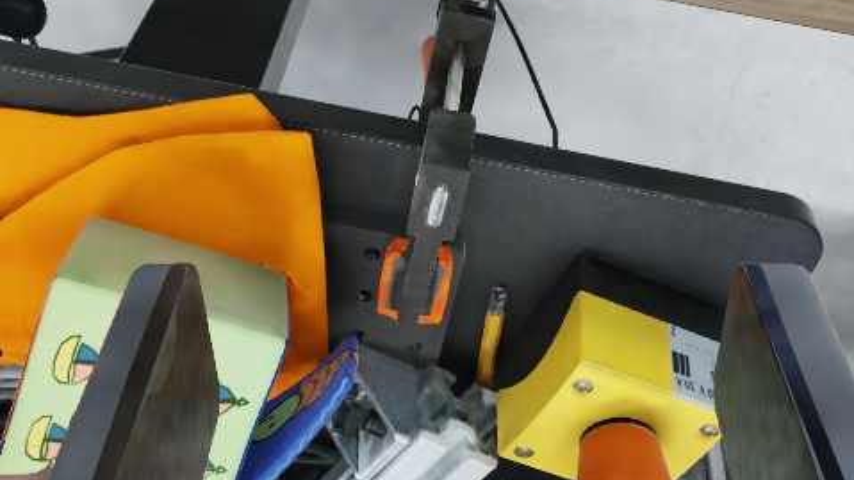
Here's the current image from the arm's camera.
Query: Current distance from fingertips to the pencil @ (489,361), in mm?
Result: The pencil @ (489,361) is 336 millimeters away.
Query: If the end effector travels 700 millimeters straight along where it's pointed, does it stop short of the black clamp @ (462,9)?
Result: nope
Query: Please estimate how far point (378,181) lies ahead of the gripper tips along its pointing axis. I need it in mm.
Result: Still 234 millimeters.
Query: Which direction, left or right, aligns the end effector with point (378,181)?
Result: Should be left.
